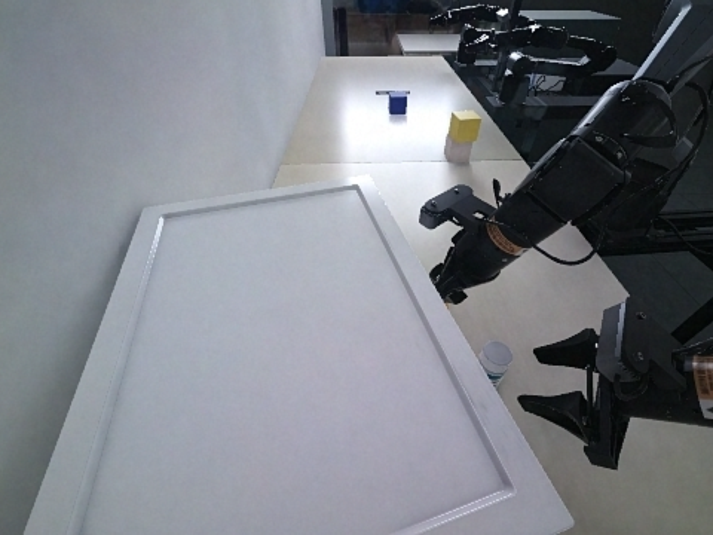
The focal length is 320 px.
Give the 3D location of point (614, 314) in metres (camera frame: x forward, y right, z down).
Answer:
(0.272, 0.230, 0.041)

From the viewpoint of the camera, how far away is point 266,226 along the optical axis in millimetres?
323

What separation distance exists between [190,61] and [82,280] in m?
0.342

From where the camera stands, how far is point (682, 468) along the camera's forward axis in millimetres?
350

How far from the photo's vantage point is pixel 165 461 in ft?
0.580

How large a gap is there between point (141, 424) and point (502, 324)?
475 mm

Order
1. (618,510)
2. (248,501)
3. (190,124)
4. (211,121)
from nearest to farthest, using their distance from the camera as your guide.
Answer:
(248,501) → (618,510) → (190,124) → (211,121)

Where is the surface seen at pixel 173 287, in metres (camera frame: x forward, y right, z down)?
(0.268, -0.147, 0.016)

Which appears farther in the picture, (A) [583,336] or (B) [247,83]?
(B) [247,83]

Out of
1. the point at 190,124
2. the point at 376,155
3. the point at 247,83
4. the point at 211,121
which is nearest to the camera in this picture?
the point at 190,124

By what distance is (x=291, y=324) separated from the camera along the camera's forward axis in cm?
23.7

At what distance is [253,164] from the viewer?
27.29 inches

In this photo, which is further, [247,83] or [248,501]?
[247,83]

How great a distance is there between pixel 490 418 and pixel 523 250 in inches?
8.19

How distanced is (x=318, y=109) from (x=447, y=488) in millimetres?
1299

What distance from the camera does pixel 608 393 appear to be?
27.9 centimetres

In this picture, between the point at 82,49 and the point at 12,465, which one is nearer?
the point at 12,465

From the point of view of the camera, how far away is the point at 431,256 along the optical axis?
62.1 cm

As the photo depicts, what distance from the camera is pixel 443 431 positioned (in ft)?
0.588

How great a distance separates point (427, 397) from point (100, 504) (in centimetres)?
17.6

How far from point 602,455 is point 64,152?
503 mm

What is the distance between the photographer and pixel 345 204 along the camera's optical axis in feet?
1.137

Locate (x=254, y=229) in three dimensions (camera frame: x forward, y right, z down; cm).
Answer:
(32.0, -9.8, -3.7)
